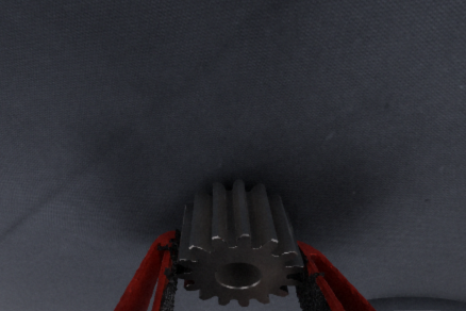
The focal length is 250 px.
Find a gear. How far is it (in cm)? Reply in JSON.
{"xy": [235, 233], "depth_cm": 7.7}
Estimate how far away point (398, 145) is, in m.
0.082
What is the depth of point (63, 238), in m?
0.125
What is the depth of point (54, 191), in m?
0.106
